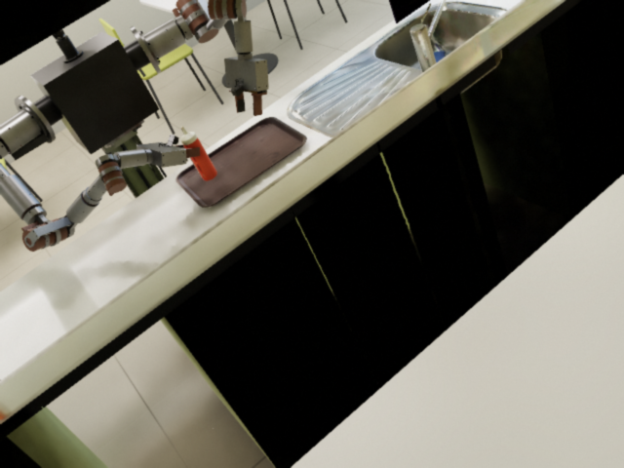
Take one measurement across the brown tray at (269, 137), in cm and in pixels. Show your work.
Actual span ≈ 41.5 cm
Edges: (189, 194), (291, 126)
Apparent span = √((291 - 189)² + (194 - 126)²) = 123 px
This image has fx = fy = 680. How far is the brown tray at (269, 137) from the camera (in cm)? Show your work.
Distance = focal length · actual span / apparent span = 680 · 41.5 / 123 = 229.4 cm
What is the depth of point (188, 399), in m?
2.842
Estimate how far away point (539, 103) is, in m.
2.532
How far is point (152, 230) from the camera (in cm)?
217.6
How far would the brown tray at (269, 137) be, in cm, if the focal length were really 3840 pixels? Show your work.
Distance = focal length · actual span / apparent span = 3840 · 41.5 / 123 = 1295.6 cm
